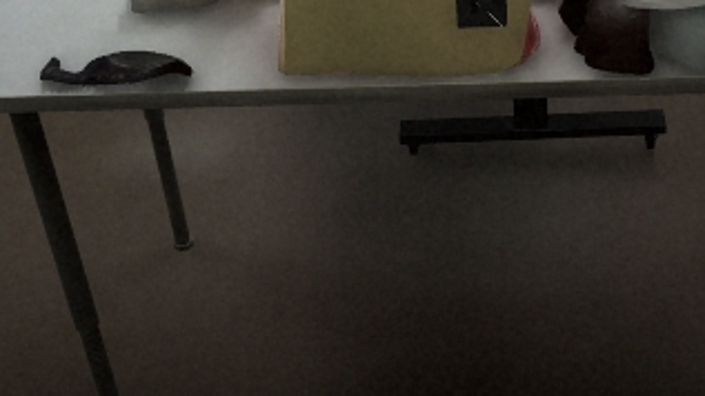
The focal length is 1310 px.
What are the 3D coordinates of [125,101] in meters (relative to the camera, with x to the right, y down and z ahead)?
(-0.337, -0.144, 1.941)

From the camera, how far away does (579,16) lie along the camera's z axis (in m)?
1.919

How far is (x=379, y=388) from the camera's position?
8.781ft

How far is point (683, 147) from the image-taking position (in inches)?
124.88

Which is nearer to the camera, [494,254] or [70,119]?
[494,254]

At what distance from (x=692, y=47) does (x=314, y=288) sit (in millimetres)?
1295

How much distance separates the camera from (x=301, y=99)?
1.914 meters

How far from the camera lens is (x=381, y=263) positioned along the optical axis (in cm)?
295.7

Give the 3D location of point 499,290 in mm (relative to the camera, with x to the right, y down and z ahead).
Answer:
(321, 201, 2858)

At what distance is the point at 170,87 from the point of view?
1.933m

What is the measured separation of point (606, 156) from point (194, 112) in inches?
42.78

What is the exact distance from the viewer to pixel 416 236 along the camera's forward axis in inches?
118.67

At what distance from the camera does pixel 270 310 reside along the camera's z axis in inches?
113.22

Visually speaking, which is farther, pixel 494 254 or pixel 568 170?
pixel 568 170

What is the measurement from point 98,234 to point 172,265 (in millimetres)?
228

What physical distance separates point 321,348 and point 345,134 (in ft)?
2.419

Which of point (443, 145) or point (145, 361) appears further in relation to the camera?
point (443, 145)
